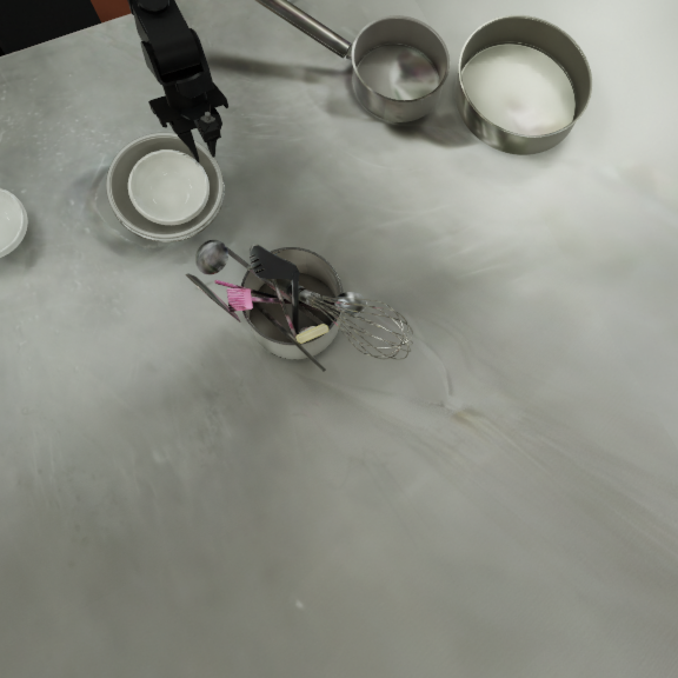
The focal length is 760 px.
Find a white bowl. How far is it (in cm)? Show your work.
Position in the image: (165, 198)
Edges: (128, 187), (209, 187)
Apparent size = 209 - 128 = 81 px
Physical size ≈ 12.2 cm
Distance = focal length · physical size / apparent size = 760 · 12.2 / 81 = 114.5 cm
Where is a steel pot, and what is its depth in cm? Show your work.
Position in the image: (542, 85)
Edges: (489, 147), (551, 23)
Apparent size = √((551 - 489)² + (147 - 23)²) = 139 px
Physical size ≈ 26.0 cm
Distance = focal length · physical size / apparent size = 760 · 26.0 / 139 = 142.2 cm
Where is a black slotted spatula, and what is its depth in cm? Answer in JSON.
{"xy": [268, 271], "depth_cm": 112.0}
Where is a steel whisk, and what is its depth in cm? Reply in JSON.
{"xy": [310, 298], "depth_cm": 116.8}
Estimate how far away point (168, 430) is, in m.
1.184
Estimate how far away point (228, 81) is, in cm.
135.1
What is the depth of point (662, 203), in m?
1.418
